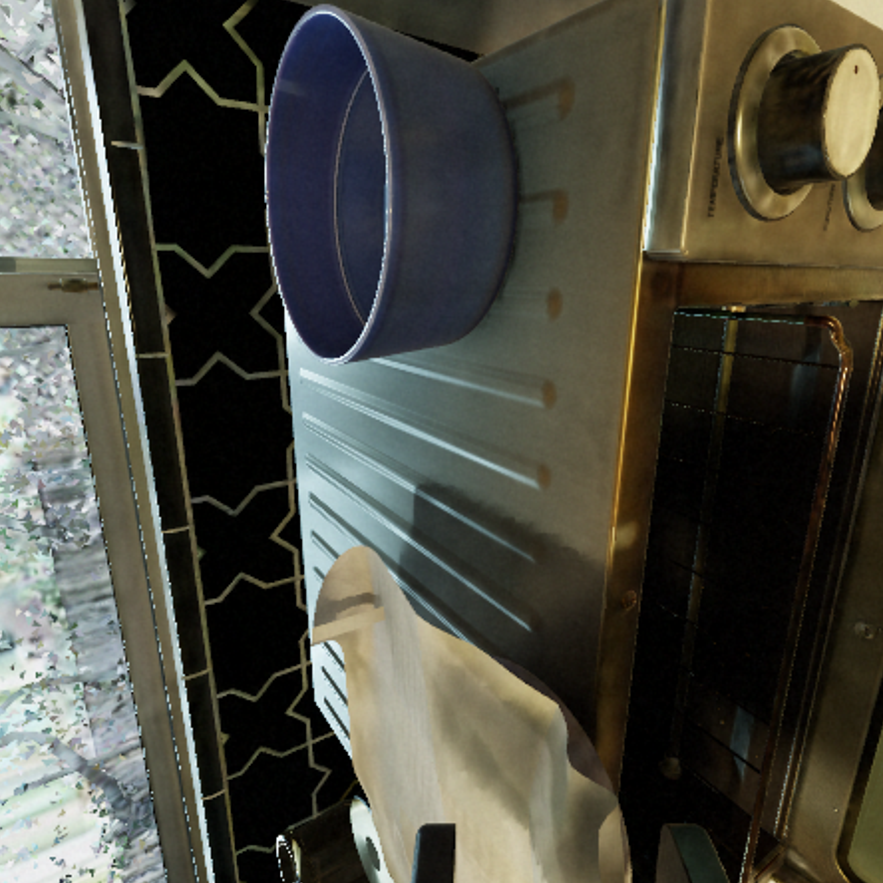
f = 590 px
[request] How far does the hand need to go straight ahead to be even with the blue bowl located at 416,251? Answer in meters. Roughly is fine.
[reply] Around 0.09 m to go.
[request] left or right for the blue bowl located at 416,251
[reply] Easy: left.
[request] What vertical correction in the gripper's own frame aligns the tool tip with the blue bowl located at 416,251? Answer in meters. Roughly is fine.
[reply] It's 0.11 m up in the gripper's frame.
